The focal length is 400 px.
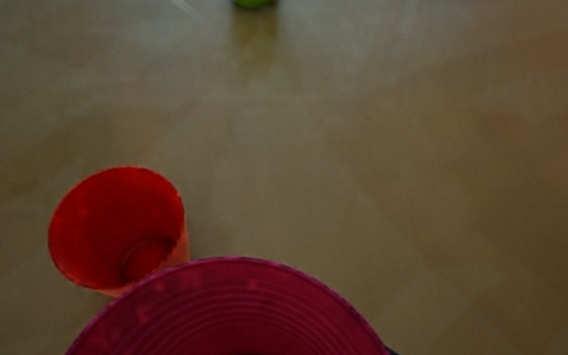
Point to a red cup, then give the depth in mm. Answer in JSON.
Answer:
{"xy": [94, 250], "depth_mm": 259}

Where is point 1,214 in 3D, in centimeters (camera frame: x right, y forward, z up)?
(-23.2, 31.4, -3.1)

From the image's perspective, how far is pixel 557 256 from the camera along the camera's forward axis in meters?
0.313

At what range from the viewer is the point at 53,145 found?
349mm

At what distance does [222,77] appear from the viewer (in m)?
0.397

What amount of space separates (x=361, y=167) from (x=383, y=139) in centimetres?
3.7

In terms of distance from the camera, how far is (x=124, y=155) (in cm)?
34.7

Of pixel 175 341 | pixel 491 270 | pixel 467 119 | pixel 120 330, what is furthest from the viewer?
pixel 467 119

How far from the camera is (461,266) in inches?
12.02

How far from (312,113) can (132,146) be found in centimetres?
16.9

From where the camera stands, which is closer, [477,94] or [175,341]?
[175,341]

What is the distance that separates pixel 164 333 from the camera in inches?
4.38

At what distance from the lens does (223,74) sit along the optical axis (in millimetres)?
399

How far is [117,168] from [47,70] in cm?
23.2

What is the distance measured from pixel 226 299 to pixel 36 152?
1.037ft

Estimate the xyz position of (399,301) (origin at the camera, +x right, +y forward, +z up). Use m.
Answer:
(0.084, 0.290, -0.091)

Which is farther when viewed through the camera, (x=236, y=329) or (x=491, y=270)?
(x=491, y=270)

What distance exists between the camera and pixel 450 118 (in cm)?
37.9
